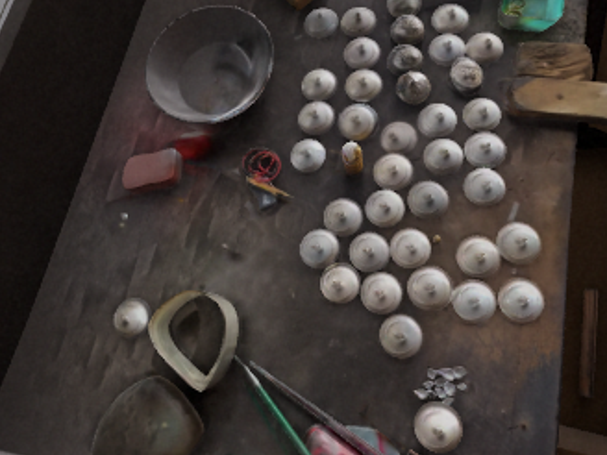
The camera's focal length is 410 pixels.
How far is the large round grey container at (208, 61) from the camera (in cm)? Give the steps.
Real size: about 11.0 cm
Edges: (146, 64), (273, 64)
Size in the image = 273 - 146 = 127 px
Distance = focal length * real size / size in the image = 410 * 11.0 / 127 = 35.5 cm
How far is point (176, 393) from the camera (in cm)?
28.0
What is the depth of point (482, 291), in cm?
27.8
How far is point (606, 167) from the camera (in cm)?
43.2
